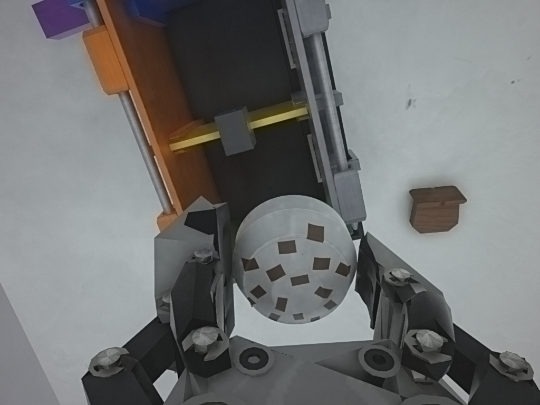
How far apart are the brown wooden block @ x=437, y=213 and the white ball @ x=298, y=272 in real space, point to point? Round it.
roughly 9 inches

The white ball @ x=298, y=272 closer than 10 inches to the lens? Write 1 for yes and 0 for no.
1

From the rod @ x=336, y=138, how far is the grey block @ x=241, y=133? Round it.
It's about 2 inches.

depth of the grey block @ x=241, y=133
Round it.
It's roughly 8 inches from the lens.

